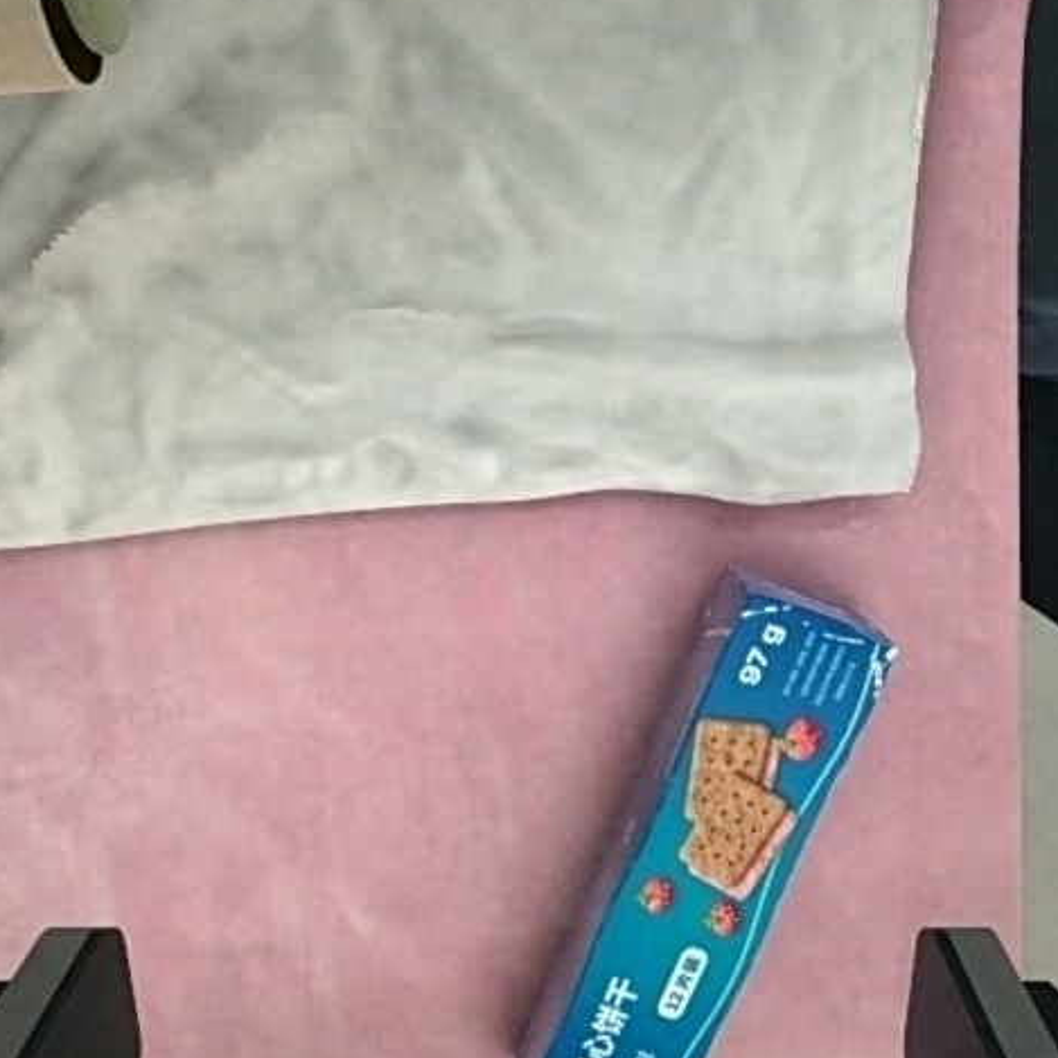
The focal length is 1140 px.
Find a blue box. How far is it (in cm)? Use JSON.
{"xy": [677, 853], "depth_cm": 37.0}
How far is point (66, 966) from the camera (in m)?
0.113
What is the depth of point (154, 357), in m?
0.379
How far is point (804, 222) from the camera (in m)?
0.363
